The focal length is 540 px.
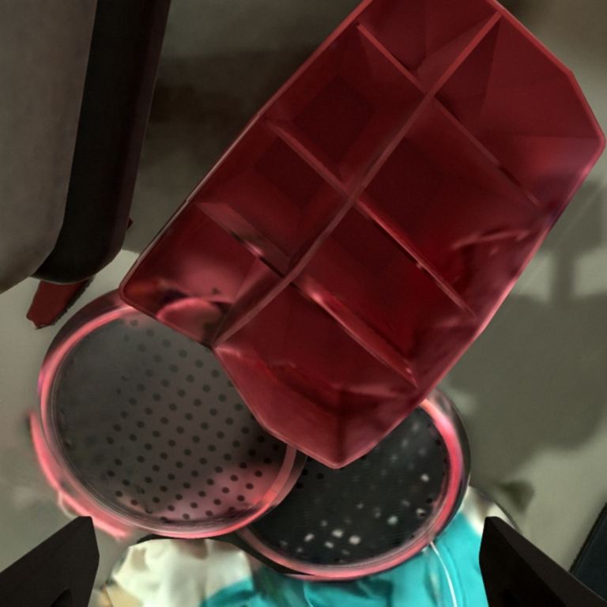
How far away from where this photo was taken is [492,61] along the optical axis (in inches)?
9.94

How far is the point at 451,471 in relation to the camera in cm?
41.9

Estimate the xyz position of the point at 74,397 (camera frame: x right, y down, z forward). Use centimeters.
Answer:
(-16.5, 6.8, 38.9)

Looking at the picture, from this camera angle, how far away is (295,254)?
0.27 m

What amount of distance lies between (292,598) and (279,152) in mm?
363

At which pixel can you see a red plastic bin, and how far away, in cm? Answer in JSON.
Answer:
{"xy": [290, 291], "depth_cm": 38.4}

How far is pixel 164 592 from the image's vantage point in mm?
432

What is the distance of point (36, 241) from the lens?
7.99 inches

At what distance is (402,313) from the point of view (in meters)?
0.33

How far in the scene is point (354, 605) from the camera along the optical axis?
46.5cm

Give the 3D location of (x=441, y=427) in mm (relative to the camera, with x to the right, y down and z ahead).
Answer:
(104, 94, 404)

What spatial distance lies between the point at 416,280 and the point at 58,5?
0.763 ft

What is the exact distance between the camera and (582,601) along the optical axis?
0.288 feet

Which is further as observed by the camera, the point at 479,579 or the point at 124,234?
the point at 479,579

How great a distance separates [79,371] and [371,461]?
0.23 m

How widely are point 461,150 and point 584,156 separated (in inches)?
2.12

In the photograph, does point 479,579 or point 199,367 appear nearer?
point 199,367

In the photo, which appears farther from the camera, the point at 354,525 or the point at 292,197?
the point at 354,525
